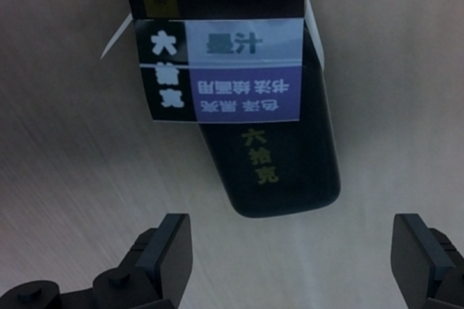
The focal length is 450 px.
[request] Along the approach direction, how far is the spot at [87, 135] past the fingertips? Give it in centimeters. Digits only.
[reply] 5.4
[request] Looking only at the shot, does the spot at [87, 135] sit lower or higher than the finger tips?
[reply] higher
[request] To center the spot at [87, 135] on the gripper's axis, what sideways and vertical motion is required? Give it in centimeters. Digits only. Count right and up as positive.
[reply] [-8.9, 2.3]
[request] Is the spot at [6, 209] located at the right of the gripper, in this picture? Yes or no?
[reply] no
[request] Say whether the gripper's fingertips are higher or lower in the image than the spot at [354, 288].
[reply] higher
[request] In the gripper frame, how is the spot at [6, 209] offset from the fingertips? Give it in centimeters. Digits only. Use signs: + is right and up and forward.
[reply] [-14.4, -2.0, 7.3]
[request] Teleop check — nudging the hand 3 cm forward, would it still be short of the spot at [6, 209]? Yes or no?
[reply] yes
